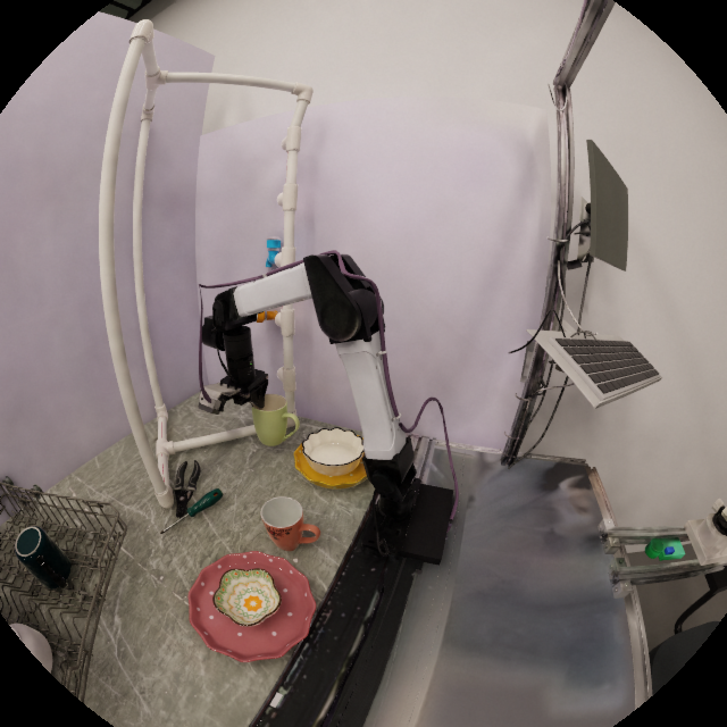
Is the wire dish rack @ (108,581) nearer to the point the photo was taken from than the orange-brown mug @ (278,524)?
(A) Yes (B) No
(A) Yes
Verify: the white scalloped bowl @ (328,444) has smaller depth from the camera than the black pliers @ (183,498).
(A) No (B) Yes
(A) No
Depth of the light green mug @ (272,412) from the viewer?
(A) 621 mm (B) 1334 mm
(A) 621 mm
I want to know how far pixel (575,634) is from the camera.
(A) 257 mm (B) 160 mm
(A) 257 mm
ok so the white pvc pipe stand @ (294,135) and the patterned scalloped bowl @ (245,595), which one is further away from the camera in this shot
(A) the white pvc pipe stand (B) the patterned scalloped bowl
(A) the white pvc pipe stand
